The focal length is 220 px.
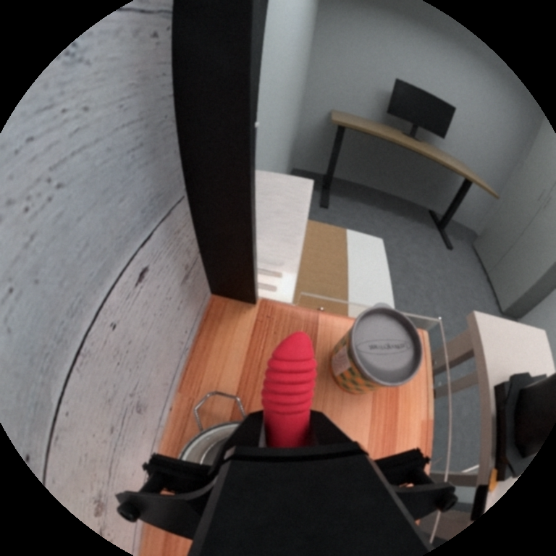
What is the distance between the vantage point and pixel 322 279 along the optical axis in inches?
15.60

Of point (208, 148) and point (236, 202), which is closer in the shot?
point (208, 148)

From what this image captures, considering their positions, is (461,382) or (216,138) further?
(461,382)

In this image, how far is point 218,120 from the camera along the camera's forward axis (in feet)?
0.28

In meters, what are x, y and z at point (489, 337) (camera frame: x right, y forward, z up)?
(0.317, 0.204, -0.090)

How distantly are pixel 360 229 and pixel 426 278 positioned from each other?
2.042 feet

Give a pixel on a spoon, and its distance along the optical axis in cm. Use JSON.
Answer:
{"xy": [284, 397], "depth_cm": 7.7}

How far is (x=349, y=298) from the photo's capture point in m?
0.38

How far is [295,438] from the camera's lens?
0.249 feet

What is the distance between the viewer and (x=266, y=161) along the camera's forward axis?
0.84 metres

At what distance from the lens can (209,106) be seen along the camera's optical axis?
0.256ft

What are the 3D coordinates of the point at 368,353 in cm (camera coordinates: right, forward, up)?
(6.7, 14.3, -5.6)

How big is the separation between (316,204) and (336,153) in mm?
480

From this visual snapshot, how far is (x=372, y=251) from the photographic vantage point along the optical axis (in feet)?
1.52

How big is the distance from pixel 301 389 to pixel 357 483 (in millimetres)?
58

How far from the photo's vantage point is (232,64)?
2.37 inches

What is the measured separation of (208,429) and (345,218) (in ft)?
5.59
